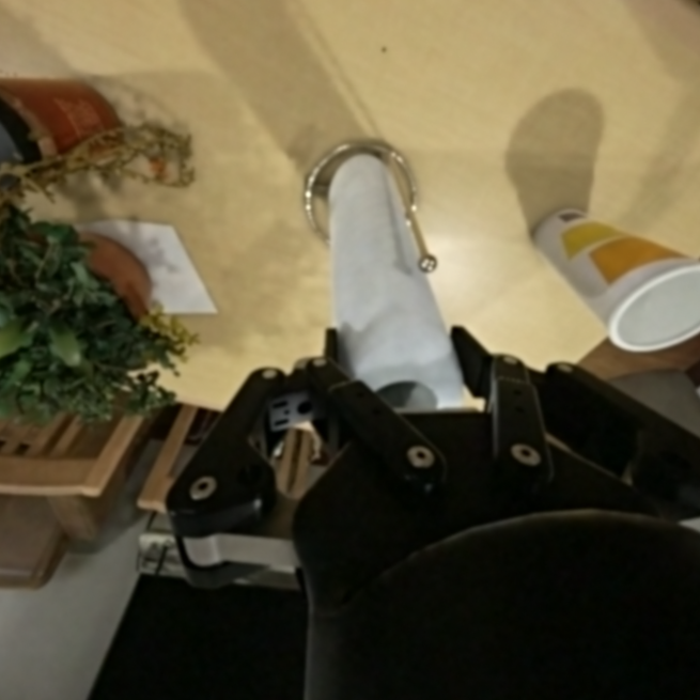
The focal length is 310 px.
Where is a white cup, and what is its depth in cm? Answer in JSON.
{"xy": [632, 292], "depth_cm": 25.4}
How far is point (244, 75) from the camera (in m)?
0.304
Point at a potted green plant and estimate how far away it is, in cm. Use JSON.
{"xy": [0, 319], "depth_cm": 19.9}
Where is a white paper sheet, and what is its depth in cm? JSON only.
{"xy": [192, 296], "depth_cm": 45.6}
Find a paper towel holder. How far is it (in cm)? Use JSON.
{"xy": [426, 260], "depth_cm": 15.6}
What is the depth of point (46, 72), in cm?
30.2
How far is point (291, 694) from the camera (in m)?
1.094
